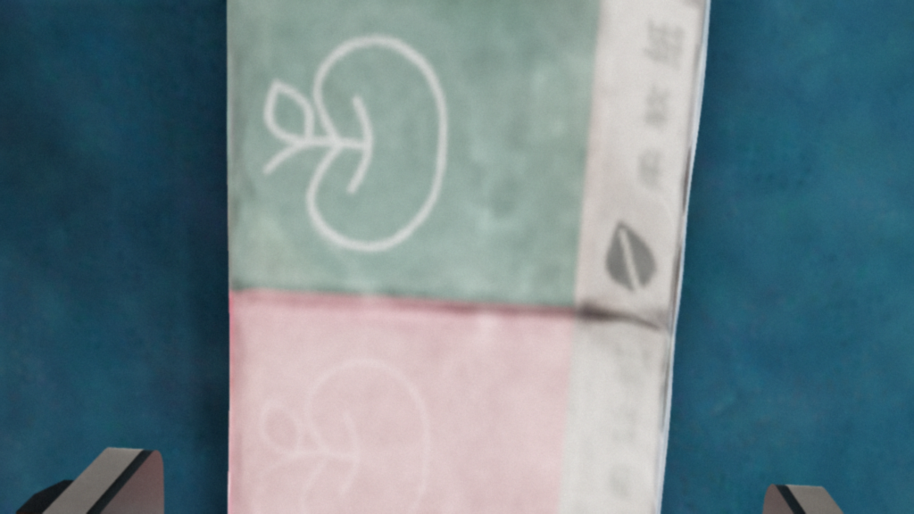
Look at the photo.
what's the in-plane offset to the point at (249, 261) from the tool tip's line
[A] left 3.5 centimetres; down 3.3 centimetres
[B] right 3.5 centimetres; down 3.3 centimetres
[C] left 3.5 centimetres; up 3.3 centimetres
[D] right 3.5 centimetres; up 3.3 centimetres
[C]
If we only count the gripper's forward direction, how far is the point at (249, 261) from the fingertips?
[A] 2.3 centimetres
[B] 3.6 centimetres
[A]
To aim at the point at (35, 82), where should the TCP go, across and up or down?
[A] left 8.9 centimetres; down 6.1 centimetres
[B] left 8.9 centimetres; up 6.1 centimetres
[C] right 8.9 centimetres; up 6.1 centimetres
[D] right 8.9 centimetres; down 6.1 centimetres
[B]
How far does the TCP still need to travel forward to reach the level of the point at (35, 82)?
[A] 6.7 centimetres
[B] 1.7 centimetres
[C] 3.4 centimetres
[A]
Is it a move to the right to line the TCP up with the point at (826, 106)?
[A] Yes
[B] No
[A]
